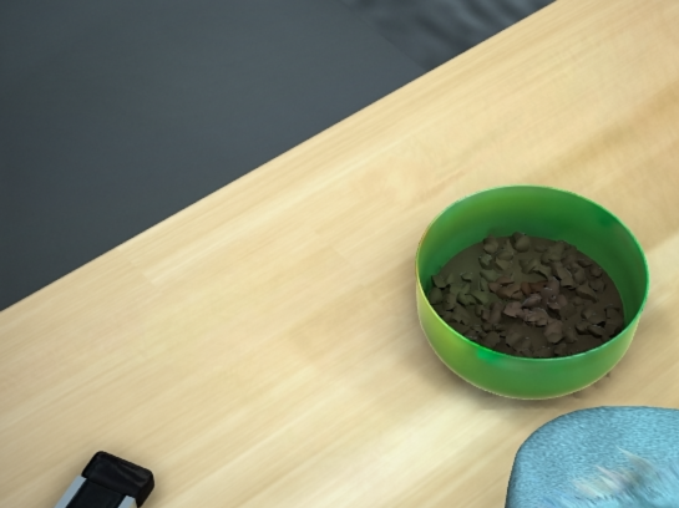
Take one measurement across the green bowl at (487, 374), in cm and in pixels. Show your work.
True span ≈ 12.2 cm
Edge pixels: (416, 291), (647, 291)
Span in the image = 647 - 416 = 231 px
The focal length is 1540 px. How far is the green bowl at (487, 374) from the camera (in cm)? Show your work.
Depth = focal length × true span / span in the image = 1540 × 12.2 / 231 = 81.3 cm
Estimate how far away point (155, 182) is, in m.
2.188
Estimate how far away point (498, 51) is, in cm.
95.9
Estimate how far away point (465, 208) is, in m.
0.816
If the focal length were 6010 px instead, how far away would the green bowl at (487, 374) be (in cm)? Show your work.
Depth = focal length × true span / span in the image = 6010 × 12.2 / 231 = 317.4 cm
